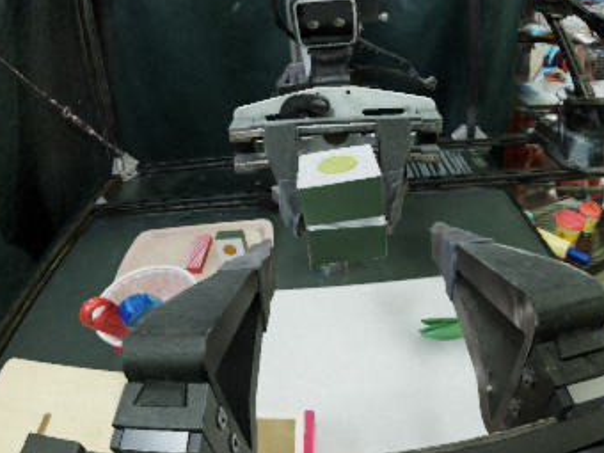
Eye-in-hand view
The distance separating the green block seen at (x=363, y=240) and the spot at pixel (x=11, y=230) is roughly twenty-two inches.
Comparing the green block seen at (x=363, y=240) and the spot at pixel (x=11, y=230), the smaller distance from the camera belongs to the green block seen at (x=363, y=240).
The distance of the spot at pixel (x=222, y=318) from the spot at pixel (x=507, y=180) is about twenty-six inches.
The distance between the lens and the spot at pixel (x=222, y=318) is four inches.
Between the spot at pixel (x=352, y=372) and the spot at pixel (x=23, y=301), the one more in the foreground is the spot at pixel (x=352, y=372).
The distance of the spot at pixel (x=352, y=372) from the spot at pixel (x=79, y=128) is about twenty-six inches.
